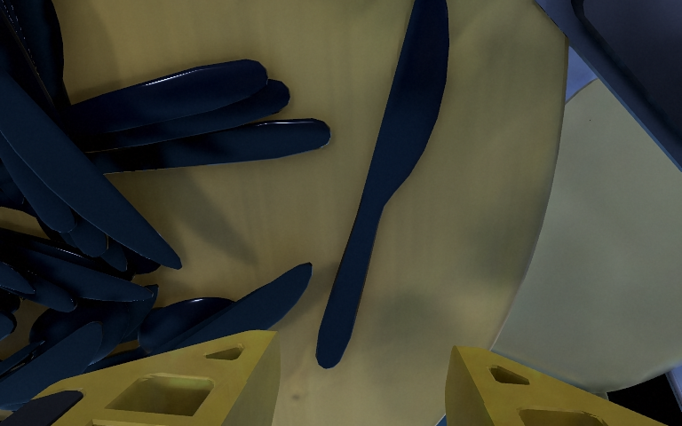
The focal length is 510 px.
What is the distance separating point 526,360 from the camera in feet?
2.049

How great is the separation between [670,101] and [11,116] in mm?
181

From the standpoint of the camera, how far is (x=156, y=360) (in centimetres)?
7.8

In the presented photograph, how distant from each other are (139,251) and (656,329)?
23.69 inches

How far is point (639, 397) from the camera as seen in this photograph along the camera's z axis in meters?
1.011

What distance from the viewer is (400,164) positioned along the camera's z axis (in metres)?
0.174

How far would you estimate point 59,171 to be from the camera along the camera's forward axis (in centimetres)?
14.1

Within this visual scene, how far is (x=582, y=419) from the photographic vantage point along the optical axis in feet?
0.231

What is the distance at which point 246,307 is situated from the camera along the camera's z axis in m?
0.188

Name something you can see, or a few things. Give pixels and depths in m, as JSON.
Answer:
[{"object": "dark knife", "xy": [423, 29], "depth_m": 0.151}]

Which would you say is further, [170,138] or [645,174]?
[645,174]

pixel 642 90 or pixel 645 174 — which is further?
pixel 645 174

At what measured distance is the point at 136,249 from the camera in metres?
0.155

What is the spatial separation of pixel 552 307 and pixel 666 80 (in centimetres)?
47.4

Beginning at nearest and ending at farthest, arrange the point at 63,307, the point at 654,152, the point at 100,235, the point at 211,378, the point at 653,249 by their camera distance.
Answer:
the point at 211,378, the point at 100,235, the point at 63,307, the point at 654,152, the point at 653,249

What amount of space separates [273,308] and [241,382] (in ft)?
0.379

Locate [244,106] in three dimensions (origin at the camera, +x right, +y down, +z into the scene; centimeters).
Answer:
(-3.1, -3.4, 16.4)

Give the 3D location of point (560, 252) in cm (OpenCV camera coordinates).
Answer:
(22.5, 4.0, 52.5)
